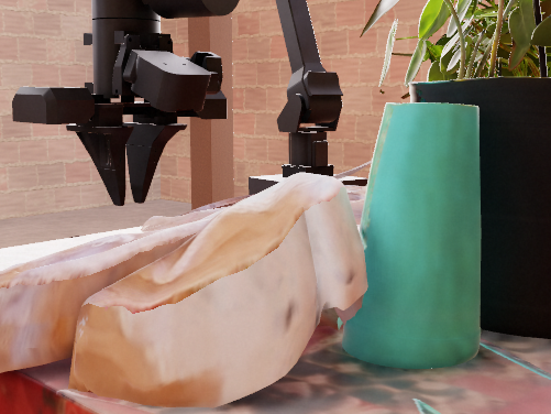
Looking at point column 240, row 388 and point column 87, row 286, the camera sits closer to point column 240, row 388.
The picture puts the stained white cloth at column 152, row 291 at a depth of 372 millimeters.
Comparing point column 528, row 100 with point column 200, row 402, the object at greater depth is point column 528, row 100.
